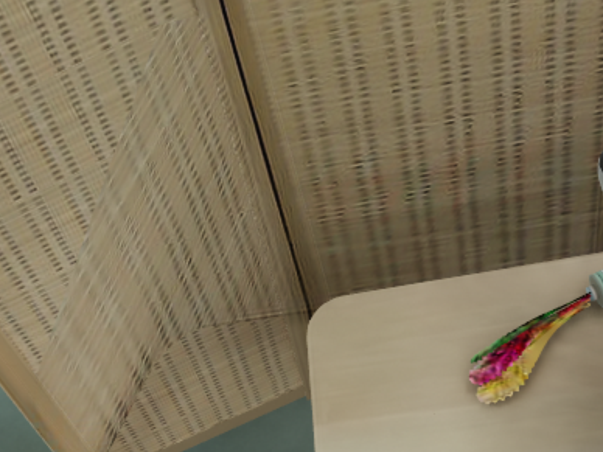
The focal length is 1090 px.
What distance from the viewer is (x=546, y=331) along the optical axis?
121.2cm

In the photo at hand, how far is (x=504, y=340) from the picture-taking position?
3.924 ft

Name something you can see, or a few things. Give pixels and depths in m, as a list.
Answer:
- colourful feather shuttlecock (516,354): 1.192 m

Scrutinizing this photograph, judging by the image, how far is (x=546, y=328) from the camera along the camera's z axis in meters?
1.215

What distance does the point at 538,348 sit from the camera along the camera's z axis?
3.958ft

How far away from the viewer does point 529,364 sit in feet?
3.926

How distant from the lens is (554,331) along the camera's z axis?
121.6 centimetres
